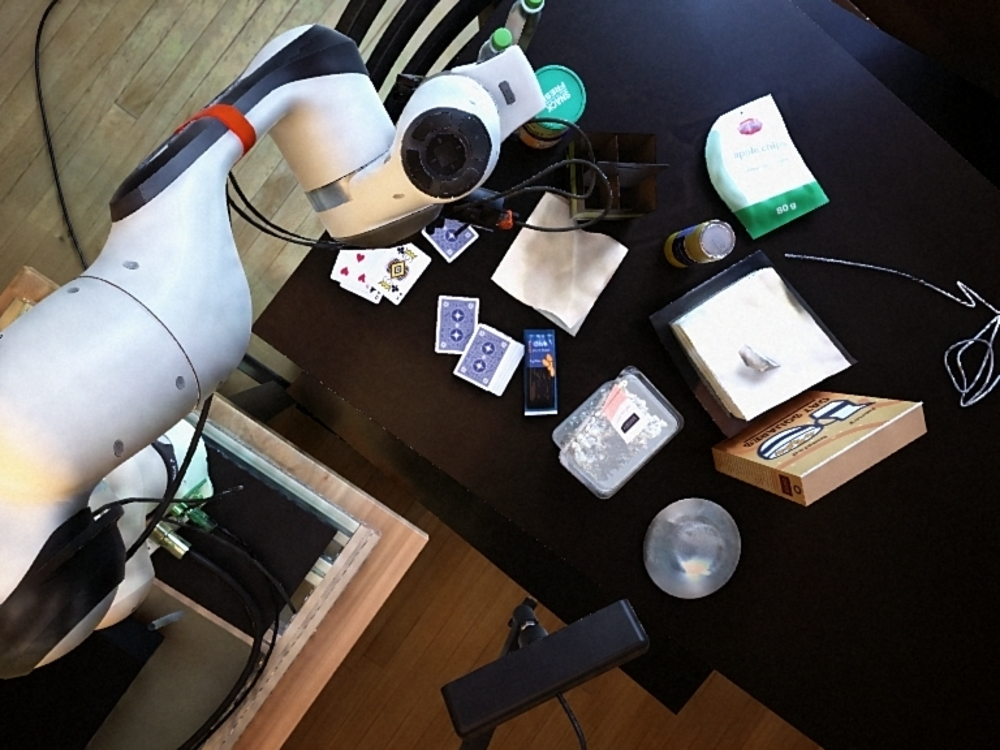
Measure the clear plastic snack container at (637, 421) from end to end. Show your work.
True size ≈ 18.5 cm
Endpoints: (571, 473), (658, 391)
Size in the image = √((658 - 571)² + (473 - 391)²) = 120 px
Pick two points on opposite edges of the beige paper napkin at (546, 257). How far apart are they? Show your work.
True size ≈ 16.1 cm
Endpoints: (515, 238), (601, 292)
Size in the image = √((601 - 515)² + (292 - 238)²) = 102 px
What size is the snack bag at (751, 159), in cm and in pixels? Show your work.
True size ≈ 20.2 cm
Endpoints: (726, 113), (787, 222)
Size in the image = √((787 - 726)² + (222 - 113)²) = 125 px
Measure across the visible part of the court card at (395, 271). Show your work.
True size ≈ 9.0 cm
Endpoints: (380, 292), (415, 246)
Size in the image = √((415 - 380)² + (292 - 246)²) = 58 px
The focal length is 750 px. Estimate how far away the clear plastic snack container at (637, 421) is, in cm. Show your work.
Distance from the camera = focal length · true size / size in the image = 750 · 18.5 / 120 = 115.6 cm
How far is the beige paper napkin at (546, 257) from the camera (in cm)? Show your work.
Distance from the camera = focal length · true size / size in the image = 750 · 16.1 / 102 = 118.4 cm
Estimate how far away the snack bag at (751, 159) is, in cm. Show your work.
Distance from the camera = focal length · true size / size in the image = 750 · 20.2 / 125 = 121.2 cm
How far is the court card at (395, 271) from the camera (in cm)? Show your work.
Distance from the camera = focal length · true size / size in the image = 750 · 9.0 / 58 = 116.4 cm
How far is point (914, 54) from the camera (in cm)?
158.2
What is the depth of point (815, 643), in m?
1.296
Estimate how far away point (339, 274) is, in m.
1.155
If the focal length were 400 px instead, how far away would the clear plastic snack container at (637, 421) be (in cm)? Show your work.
Distance from the camera = focal length · true size / size in the image = 400 · 18.5 / 120 = 61.7 cm
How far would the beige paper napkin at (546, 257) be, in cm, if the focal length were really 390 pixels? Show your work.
Distance from the camera = focal length · true size / size in the image = 390 · 16.1 / 102 = 61.6 cm
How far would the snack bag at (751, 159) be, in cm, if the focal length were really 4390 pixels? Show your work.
Distance from the camera = focal length · true size / size in the image = 4390 · 20.2 / 125 = 709.4 cm
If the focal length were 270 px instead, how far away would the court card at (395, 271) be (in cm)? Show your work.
Distance from the camera = focal length · true size / size in the image = 270 · 9.0 / 58 = 41.9 cm
